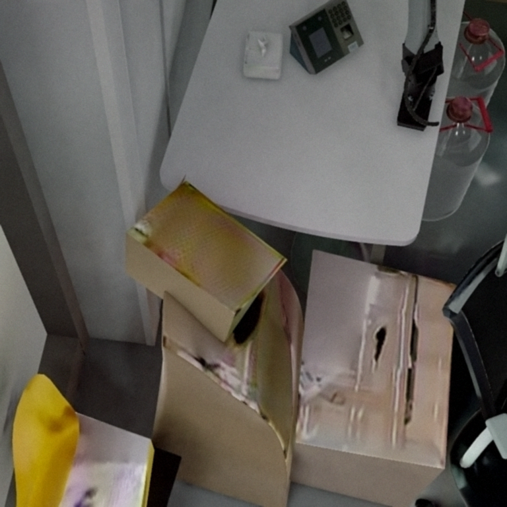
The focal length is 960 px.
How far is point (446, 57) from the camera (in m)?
2.333
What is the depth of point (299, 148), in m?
2.209
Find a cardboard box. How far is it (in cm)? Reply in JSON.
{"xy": [373, 360], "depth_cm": 227.0}
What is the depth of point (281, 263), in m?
2.045
